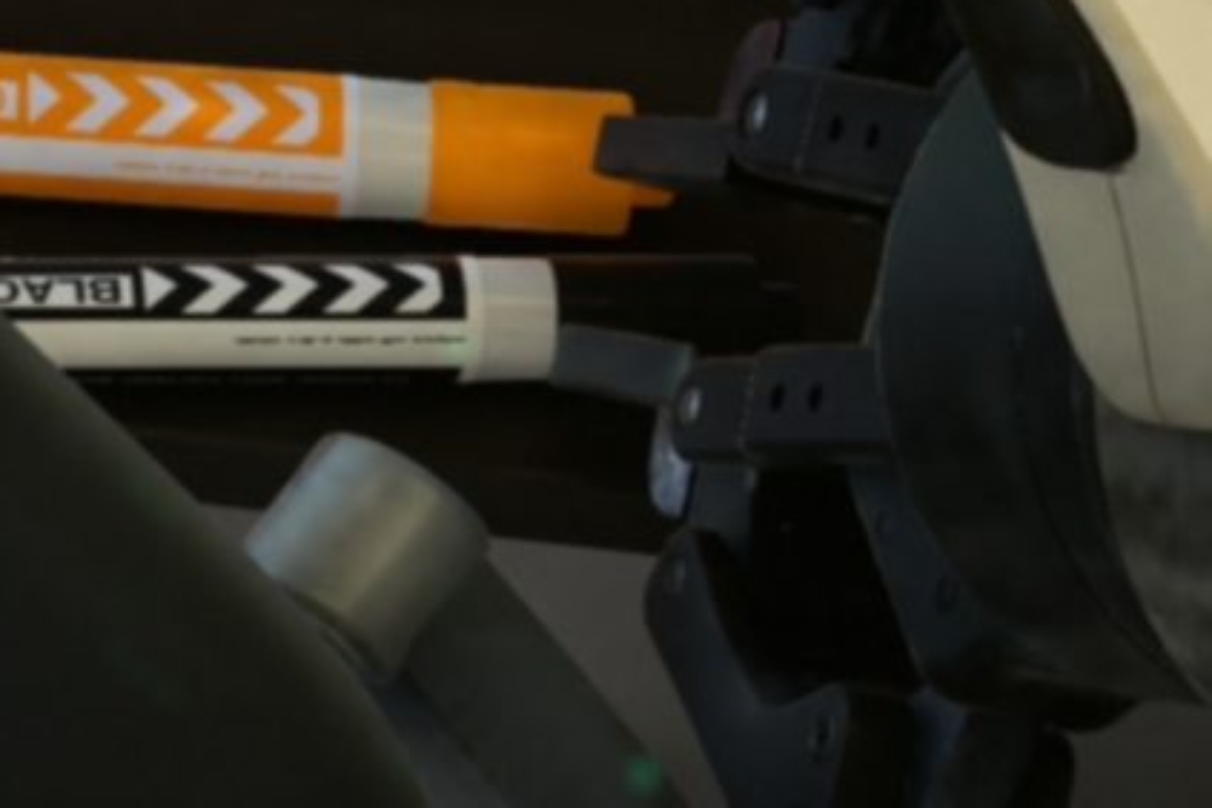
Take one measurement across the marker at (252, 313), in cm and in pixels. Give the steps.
Actual size ≈ 1.5 cm
Edges: (252, 257), (252, 381)
Size in pixels = 381 - 257 = 124 px
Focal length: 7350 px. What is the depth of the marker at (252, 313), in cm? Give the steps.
Depth = focal length · actual size / size in pixels = 7350 · 1.5 / 124 = 88.9 cm
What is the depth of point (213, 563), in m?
0.760
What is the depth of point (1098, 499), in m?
0.677
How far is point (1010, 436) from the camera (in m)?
0.694
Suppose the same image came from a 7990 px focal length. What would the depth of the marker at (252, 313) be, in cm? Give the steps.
Depth = focal length · actual size / size in pixels = 7990 · 1.5 / 124 = 96.7 cm
